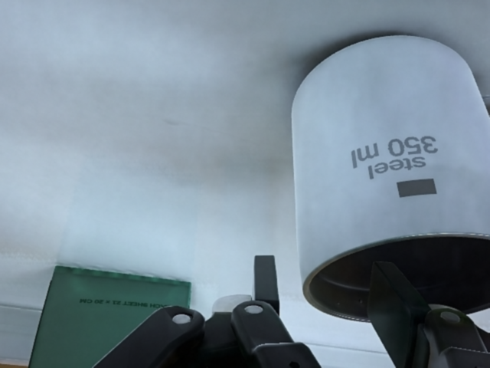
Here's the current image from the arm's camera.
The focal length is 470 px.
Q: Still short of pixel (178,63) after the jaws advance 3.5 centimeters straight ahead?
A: yes
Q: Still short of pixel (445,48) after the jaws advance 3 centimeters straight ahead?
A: yes
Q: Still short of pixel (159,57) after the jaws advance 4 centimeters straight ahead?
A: yes
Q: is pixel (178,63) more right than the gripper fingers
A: no
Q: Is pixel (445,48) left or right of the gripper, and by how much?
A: 0.055 meters to the right
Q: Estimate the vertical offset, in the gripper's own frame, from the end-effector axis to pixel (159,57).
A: 0.078 meters up
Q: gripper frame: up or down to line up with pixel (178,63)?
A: up
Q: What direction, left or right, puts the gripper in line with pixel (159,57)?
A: left
